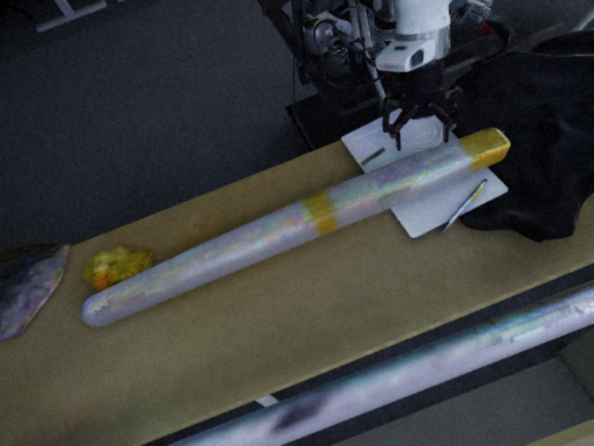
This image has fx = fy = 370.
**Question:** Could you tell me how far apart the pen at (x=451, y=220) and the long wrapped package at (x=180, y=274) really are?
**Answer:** Close to 0.501 metres.

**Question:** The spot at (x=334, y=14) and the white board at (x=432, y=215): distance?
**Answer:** I get 0.697 metres.

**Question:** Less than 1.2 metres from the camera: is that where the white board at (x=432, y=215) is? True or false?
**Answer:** true

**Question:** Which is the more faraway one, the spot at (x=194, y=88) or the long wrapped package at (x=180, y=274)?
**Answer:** My answer is the spot at (x=194, y=88).

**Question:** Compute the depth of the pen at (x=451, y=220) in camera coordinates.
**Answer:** About 0.659 metres from the camera.

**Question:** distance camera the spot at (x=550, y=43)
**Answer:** The spot at (x=550, y=43) sits about 0.870 metres away.

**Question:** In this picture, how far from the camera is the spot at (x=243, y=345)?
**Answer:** Its depth is about 0.636 metres.

